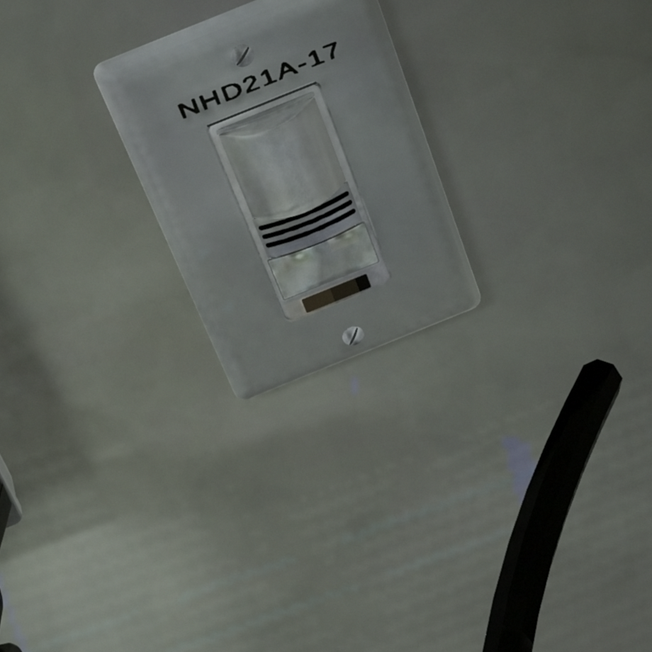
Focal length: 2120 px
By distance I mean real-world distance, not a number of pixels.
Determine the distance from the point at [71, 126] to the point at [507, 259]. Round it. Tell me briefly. Close to 14 cm.
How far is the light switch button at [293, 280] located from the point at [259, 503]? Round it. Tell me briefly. I get 8 cm.
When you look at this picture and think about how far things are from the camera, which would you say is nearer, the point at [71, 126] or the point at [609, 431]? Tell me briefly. The nearer one is the point at [71, 126].
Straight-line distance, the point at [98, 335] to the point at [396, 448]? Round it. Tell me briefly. The distance is about 10 cm.
